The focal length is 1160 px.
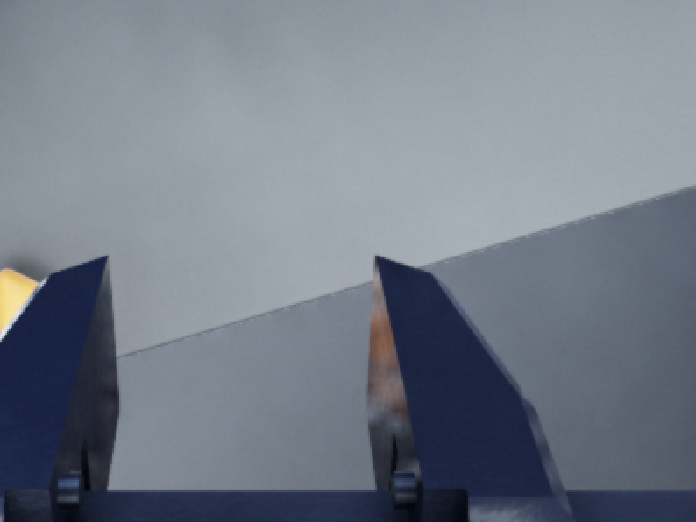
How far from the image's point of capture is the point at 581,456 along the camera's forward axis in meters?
1.252

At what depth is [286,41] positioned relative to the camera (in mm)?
243

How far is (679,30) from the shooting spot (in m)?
0.265

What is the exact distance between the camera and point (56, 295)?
14.1 centimetres

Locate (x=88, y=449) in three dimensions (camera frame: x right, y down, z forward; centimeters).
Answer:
(-3.0, 2.2, 13.3)

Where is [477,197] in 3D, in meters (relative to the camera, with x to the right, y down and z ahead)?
(0.028, -0.014, 0.257)

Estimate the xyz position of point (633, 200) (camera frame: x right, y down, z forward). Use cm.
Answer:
(6.4, -1.4, 26.7)

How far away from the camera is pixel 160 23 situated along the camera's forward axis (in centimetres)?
23.6

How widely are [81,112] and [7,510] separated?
0.455 ft

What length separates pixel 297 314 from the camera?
1155 mm

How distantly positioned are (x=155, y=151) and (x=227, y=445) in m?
0.940

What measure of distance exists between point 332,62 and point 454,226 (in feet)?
0.148

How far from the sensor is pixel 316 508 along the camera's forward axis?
121 mm

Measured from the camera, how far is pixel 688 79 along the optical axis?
0.876 feet

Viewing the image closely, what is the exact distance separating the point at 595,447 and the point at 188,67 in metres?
1.085

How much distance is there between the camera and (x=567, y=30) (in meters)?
0.258
